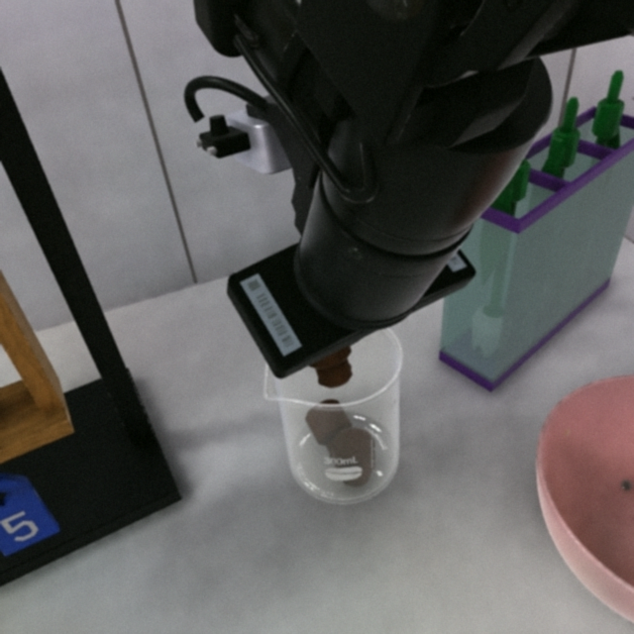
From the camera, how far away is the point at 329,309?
0.248 metres

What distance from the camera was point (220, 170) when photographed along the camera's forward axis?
52.0 centimetres

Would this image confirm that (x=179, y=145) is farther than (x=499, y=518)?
Yes

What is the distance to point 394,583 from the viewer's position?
35.2cm

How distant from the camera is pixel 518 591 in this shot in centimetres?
34.3

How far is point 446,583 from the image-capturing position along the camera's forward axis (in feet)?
1.147

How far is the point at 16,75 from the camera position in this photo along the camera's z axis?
0.421 meters

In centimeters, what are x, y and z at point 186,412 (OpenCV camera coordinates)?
(-10.0, 7.3, 46.1)

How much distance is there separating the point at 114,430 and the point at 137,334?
12.0 cm

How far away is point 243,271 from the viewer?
0.261m

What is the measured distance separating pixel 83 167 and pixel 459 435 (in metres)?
0.352

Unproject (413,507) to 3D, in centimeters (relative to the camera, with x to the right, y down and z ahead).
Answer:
(6.2, 12.2, 38.7)

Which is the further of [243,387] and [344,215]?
[243,387]

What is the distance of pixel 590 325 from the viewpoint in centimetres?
49.7

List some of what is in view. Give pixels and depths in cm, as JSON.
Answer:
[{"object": "tulip", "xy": [567, 125], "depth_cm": 38.8}, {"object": "green plant stem", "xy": [559, 149], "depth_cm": 39.2}]

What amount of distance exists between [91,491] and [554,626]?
0.290 meters

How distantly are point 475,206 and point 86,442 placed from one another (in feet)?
1.137

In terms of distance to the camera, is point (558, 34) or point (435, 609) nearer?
point (558, 34)
